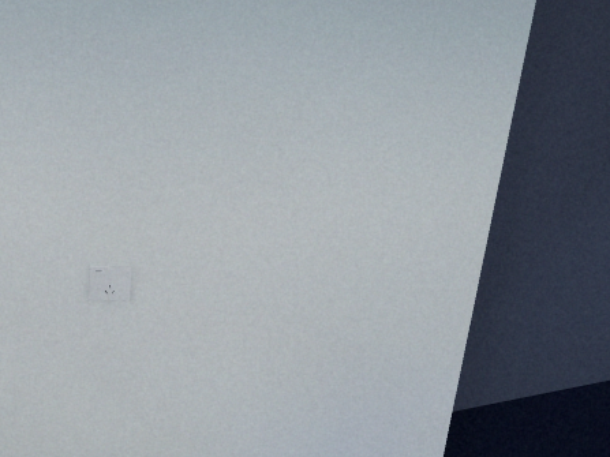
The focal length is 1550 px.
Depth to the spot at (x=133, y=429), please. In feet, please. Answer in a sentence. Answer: The camera is separated from the spot at (x=133, y=429) by 11.4 feet.
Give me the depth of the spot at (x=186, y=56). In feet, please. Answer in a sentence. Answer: From the viewpoint of this photo, the spot at (x=186, y=56) is 9.8 feet away.
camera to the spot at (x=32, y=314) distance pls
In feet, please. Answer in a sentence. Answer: Seen from the camera, the spot at (x=32, y=314) lies at a depth of 10.7 feet.
